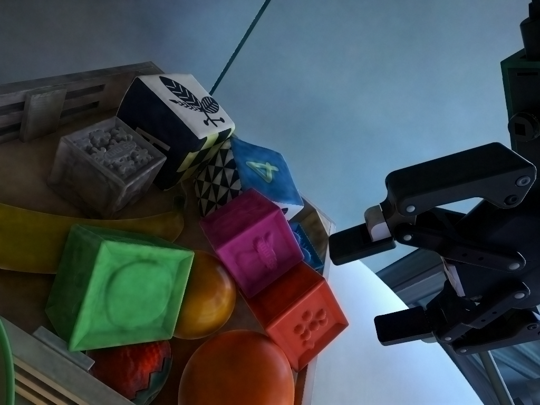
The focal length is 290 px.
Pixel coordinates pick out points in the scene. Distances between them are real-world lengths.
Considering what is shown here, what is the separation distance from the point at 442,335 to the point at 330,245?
0.340 feet

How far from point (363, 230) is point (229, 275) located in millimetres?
98

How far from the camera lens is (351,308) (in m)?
0.378

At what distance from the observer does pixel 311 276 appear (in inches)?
8.27

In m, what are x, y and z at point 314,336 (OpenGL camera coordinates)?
(0.033, -0.100, -0.214)

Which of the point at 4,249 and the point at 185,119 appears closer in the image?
the point at 4,249

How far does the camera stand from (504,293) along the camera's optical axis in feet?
0.540

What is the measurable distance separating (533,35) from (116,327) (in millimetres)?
291

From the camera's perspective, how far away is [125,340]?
0.152 metres

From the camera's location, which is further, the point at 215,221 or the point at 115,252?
the point at 215,221

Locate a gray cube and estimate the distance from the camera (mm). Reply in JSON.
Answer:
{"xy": [121, 160], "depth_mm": 216}

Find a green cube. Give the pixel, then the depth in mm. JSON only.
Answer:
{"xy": [109, 275], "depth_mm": 146}

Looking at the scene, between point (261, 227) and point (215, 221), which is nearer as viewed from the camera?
point (261, 227)

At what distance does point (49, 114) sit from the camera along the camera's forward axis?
0.233 metres

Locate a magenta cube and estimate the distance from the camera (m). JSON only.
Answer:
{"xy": [243, 221], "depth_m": 0.211}

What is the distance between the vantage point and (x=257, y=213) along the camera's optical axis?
0.702ft

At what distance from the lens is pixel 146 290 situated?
158mm

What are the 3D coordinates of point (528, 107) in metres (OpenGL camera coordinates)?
(0.177, 0.065, -0.196)

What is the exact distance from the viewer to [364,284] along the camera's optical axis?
0.434 metres

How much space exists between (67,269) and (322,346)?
0.587ft
